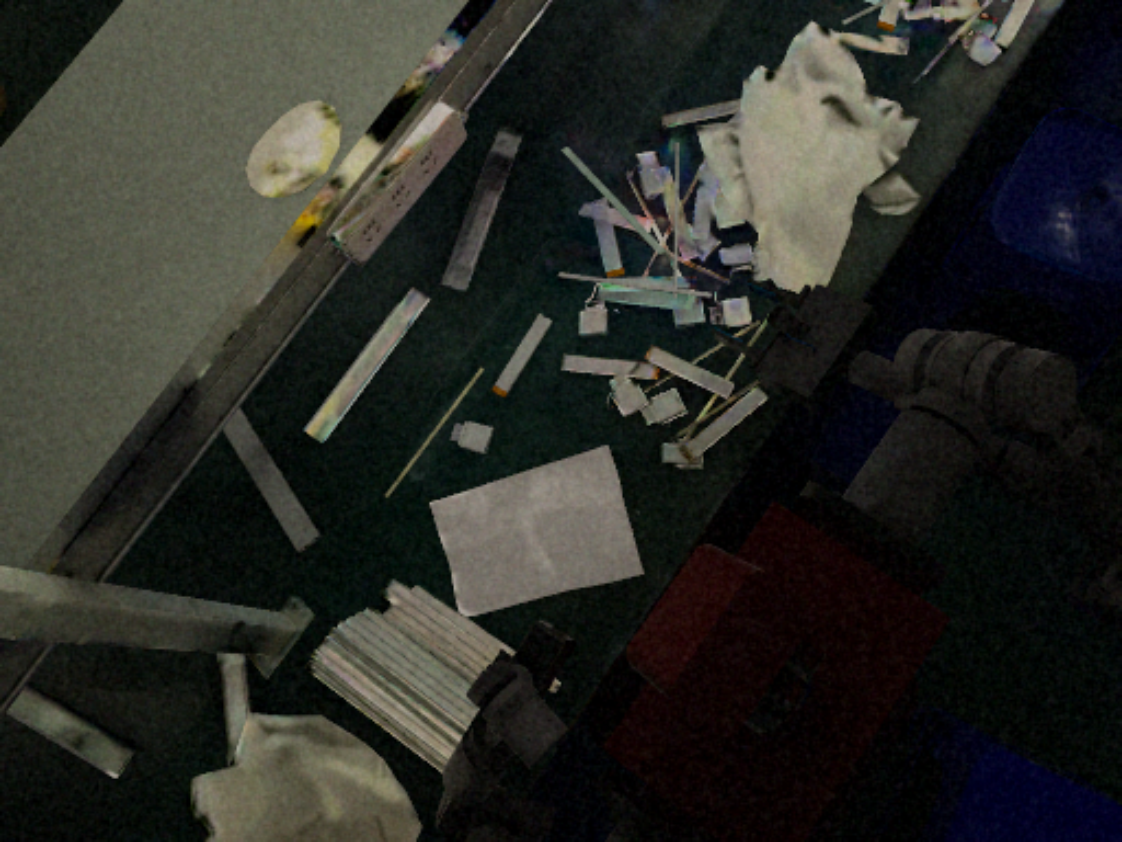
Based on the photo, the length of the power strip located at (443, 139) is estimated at 0.6ft.
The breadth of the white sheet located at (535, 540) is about 0.6ft.
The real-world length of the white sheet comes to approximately 0.9ft.
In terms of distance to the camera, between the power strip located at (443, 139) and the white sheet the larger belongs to the white sheet.
